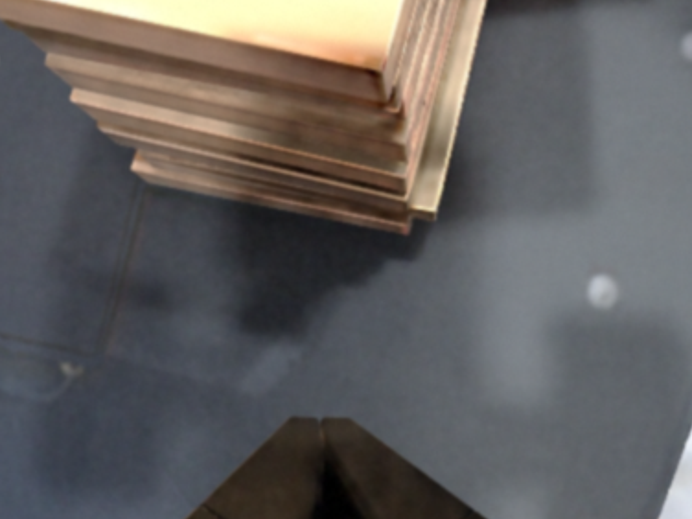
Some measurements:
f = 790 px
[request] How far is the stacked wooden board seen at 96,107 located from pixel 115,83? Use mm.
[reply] 18
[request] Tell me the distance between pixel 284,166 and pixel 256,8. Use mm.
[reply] 77
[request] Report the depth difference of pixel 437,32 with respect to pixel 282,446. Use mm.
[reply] 93
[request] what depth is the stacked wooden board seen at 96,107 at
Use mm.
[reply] 205
